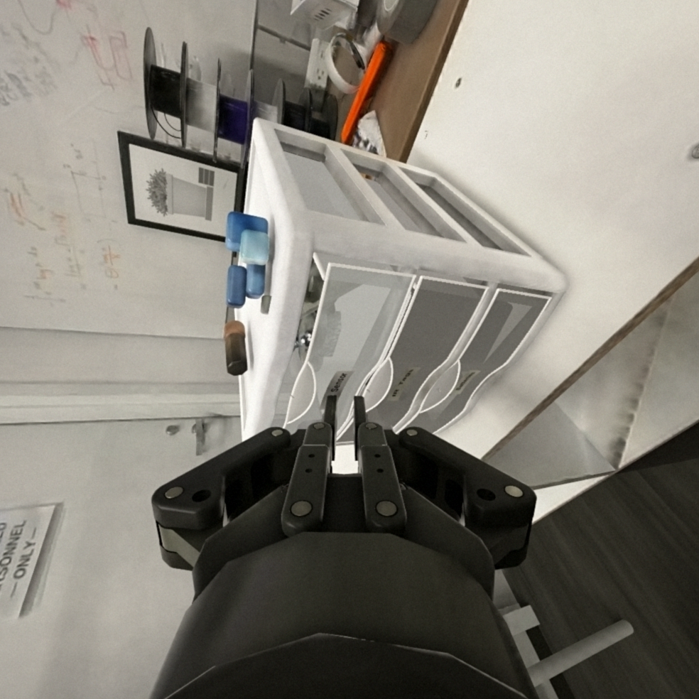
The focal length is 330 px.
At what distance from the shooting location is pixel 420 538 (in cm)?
9.3

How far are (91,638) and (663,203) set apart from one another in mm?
1320

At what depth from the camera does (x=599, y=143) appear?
0.626 feet

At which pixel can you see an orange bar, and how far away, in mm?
(361,99), 629 mm

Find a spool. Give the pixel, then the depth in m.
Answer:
(235,128), 0.775 m

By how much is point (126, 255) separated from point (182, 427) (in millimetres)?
674

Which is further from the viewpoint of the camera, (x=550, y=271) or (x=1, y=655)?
(x=1, y=655)

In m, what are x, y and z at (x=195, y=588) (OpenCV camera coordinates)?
(-0.040, 0.061, 0.082)

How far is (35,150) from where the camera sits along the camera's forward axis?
896 mm

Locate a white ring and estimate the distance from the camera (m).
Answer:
(359,50), 0.604 m

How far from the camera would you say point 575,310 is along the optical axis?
19.8cm

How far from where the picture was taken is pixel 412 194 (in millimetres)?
245

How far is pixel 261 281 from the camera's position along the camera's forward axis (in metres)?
0.177

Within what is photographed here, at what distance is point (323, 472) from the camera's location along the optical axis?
0.113m

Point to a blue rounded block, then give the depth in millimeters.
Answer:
[247,236], 168 millimeters

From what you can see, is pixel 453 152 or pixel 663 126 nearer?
pixel 663 126

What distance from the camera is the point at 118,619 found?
0.854m

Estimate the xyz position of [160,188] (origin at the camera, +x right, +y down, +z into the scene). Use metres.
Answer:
(-0.595, -0.504, 1.022)

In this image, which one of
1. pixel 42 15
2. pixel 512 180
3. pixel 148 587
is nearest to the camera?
pixel 512 180

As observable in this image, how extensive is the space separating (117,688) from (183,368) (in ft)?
3.114

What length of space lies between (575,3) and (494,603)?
5.071 feet
